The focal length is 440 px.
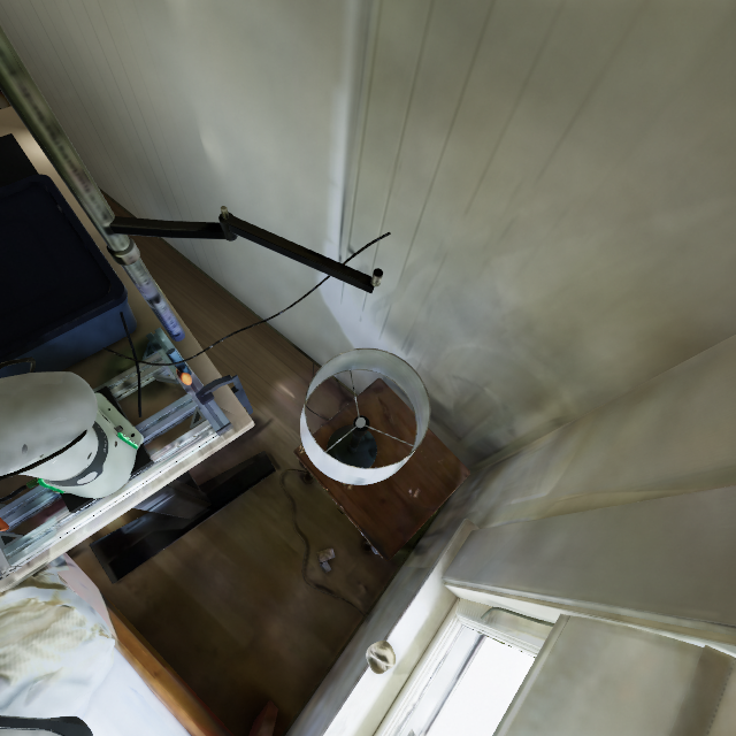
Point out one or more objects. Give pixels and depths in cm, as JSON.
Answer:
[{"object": "table lamp", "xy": [346, 461], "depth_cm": 128.4}]

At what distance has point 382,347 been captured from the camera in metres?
1.444

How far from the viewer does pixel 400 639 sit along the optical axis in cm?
100.1

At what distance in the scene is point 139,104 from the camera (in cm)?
132.3

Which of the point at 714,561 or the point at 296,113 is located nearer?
the point at 714,561

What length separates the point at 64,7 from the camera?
3.952ft

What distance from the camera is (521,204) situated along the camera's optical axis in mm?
726

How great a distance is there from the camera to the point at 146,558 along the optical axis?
1.533m

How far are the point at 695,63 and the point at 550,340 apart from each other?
51.9 centimetres

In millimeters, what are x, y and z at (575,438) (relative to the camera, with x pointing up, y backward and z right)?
(-153, -951, 448)

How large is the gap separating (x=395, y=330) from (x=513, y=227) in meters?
0.581

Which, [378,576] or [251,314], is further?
[251,314]

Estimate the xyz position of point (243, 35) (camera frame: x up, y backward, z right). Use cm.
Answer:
(64.6, -85.5, -24.2)

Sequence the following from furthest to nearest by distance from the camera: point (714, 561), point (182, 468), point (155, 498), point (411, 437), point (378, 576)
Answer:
point (378, 576) > point (411, 437) > point (155, 498) > point (182, 468) > point (714, 561)

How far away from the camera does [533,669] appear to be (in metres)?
0.511

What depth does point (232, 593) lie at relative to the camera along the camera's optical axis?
1.591 metres

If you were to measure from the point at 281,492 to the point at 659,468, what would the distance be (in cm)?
142.3

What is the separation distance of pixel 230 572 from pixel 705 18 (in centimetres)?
181.7
